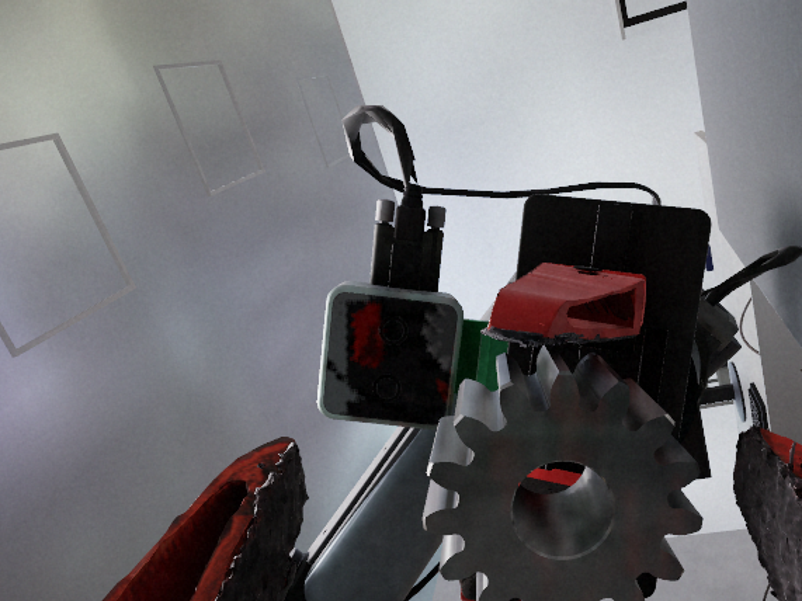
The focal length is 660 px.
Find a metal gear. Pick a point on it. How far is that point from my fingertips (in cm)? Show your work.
Where the fingertips would meet: pixel (517, 491), depth: about 9.9 cm
Metal gear: pixel (608, 507), depth: about 10.2 cm
Forward = object depth - fingertip depth = 10.2 - 9.9 = 0.3 cm
Right of the fingertips: about 1.4 cm
Down from the fingertips: about 0.3 cm
Straight-line distance = sqrt(forward^2 + right^2 + down^2) = sqrt(0.3^2 + 1.4^2 + 0.3^2) = 1.5 cm
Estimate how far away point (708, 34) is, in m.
0.70
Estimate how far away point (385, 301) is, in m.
0.20
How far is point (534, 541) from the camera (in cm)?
10.3
